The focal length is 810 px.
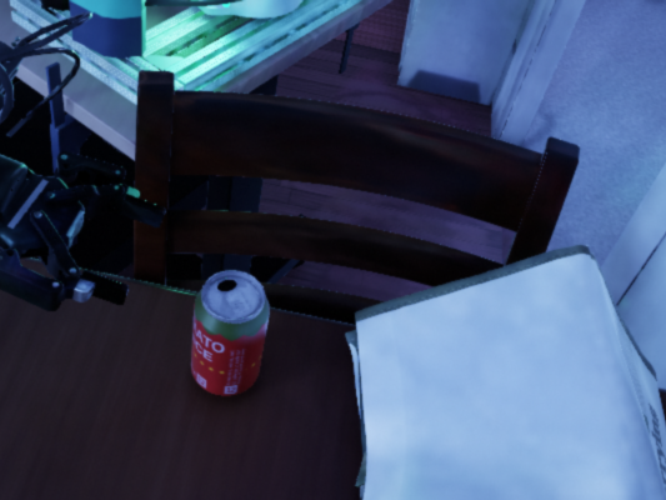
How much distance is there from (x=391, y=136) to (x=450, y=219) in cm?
129.7

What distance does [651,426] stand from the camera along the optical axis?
73.3cm

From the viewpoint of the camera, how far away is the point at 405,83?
2409 mm

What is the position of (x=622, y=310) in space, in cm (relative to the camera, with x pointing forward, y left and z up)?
(116.4, -41.8, -8.7)

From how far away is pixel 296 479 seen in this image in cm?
72.8

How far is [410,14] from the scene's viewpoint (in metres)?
2.50

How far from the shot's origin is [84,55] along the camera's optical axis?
3.361ft

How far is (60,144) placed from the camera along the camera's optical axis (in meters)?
1.01

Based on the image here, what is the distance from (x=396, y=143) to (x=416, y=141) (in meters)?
0.02

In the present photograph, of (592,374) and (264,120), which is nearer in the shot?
(592,374)

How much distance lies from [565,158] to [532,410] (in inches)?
10.13

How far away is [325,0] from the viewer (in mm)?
1157

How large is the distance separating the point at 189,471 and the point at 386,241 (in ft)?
1.03

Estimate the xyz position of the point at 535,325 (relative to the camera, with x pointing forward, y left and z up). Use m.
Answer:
(0.691, -0.173, -0.065)

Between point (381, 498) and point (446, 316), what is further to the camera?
point (446, 316)

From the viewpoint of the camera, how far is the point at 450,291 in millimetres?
753

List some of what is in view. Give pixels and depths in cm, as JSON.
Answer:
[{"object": "red juice can", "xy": [228, 346], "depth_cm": 69.7}, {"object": "wooden chair", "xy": [274, 149], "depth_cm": 80.9}]

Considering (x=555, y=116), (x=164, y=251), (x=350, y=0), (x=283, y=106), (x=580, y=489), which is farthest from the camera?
(x=555, y=116)
